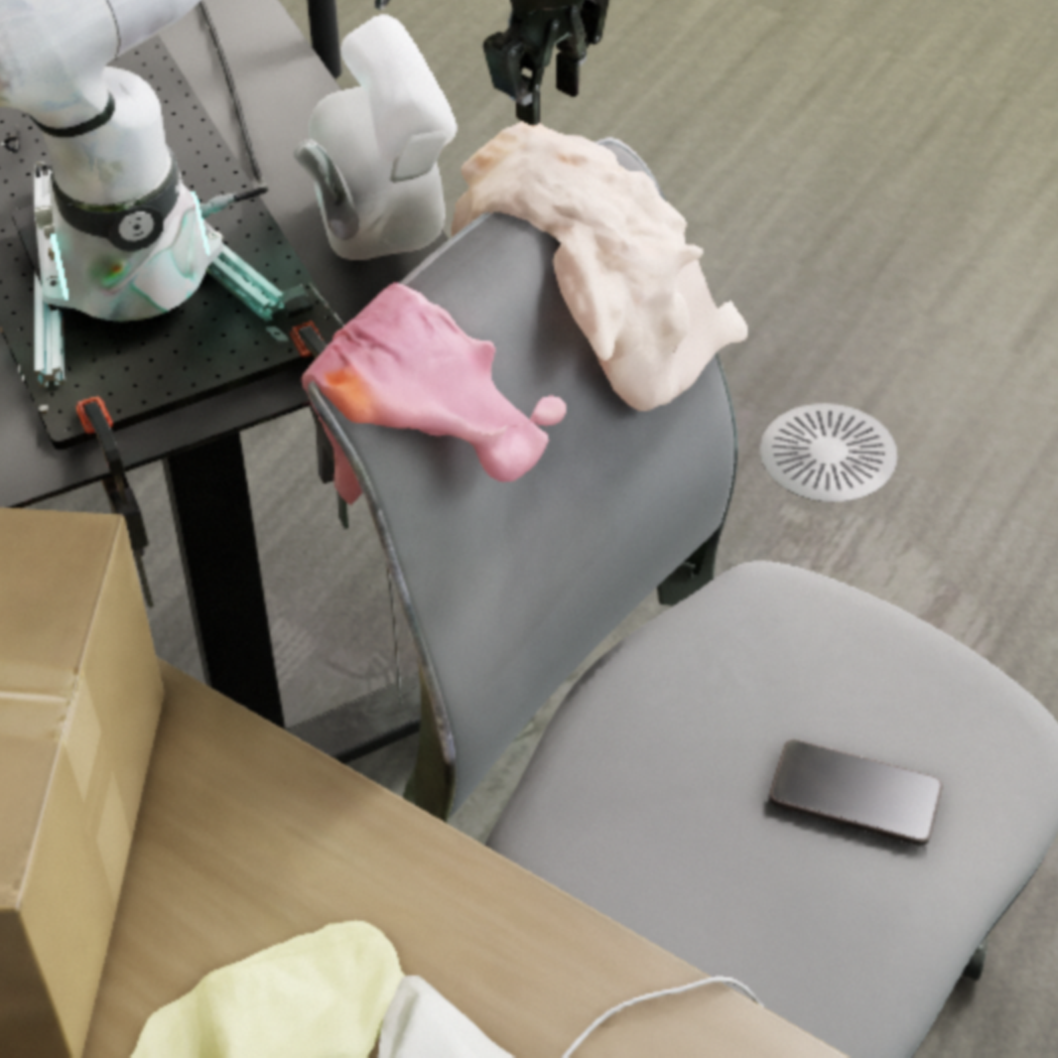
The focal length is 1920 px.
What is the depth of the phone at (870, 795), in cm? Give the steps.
Actual span ≈ 15.4 cm
Edges: (775, 769), (936, 814)
Span in the image = √((936 − 775)² + (814 − 769)²) = 167 px
Distance = focal length × actual span / span in the image = 1920 × 15.4 / 167 = 177.1 cm
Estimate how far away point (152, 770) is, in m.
1.693
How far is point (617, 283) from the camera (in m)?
1.691
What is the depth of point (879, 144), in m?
3.388
